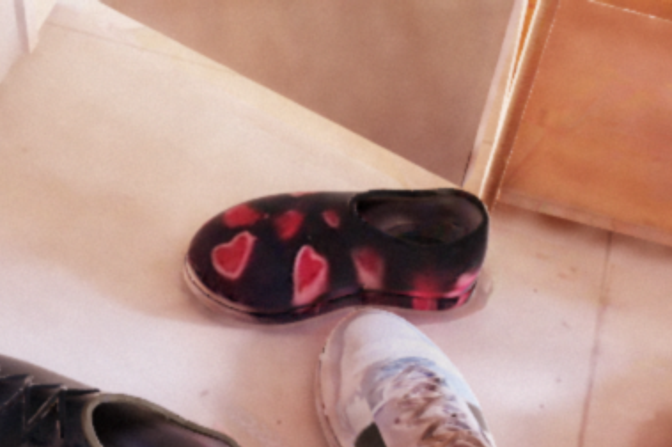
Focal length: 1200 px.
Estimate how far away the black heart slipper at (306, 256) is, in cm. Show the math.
Actual size ≈ 20.3 cm
Endpoints: (184, 261), (487, 250)
Apparent size = √((487 - 184)² + (261 - 250)²) = 303 px
Distance from the camera = focal length · actual size / apparent size = 1200 · 20.3 / 303 = 80.4 cm
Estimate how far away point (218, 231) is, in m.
0.798
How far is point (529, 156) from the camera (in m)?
0.903
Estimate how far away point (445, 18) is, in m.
0.710
